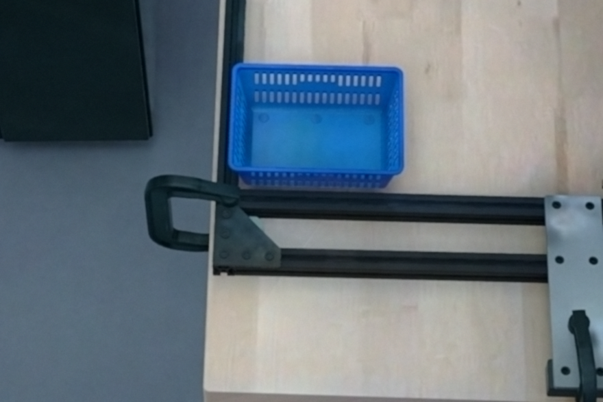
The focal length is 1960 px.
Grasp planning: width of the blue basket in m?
0.16m

